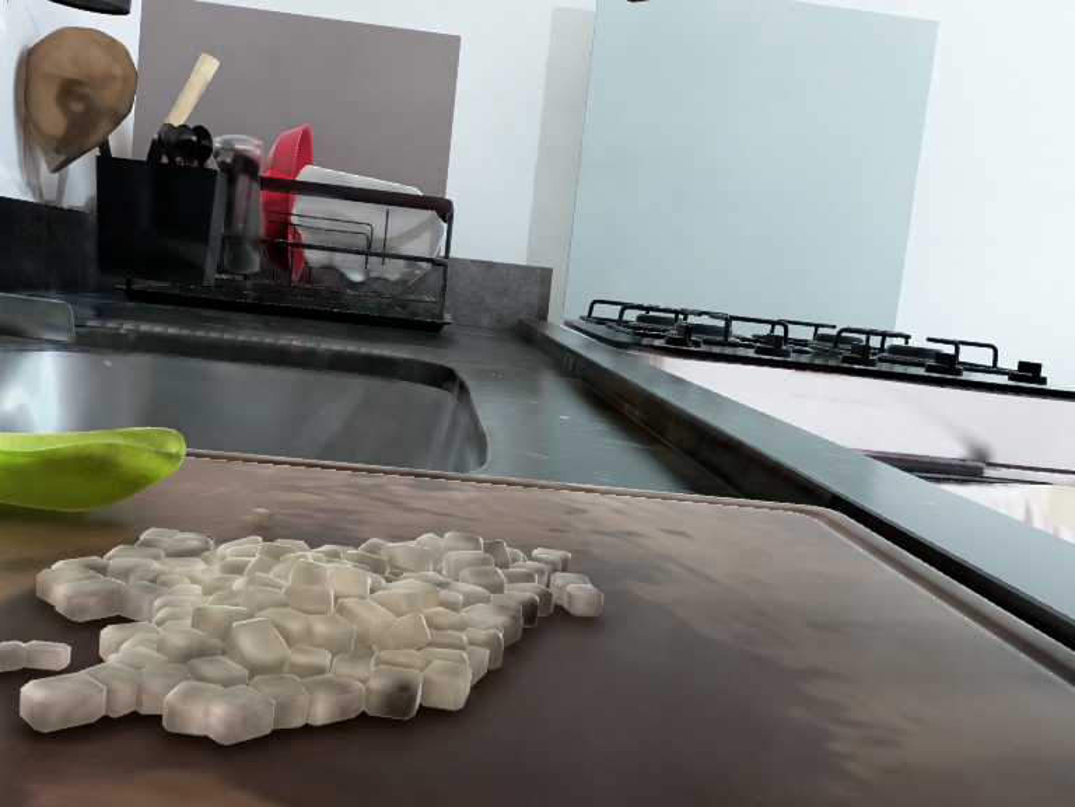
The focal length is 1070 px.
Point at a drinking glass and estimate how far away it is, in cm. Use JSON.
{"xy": [247, 258], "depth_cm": 127.5}
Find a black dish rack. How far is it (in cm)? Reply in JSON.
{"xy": [160, 237], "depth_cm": 116.8}
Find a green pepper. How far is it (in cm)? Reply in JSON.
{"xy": [53, 460], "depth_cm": 19.6}
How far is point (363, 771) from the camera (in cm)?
11.6
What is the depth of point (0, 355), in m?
0.812
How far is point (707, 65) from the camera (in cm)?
154.8
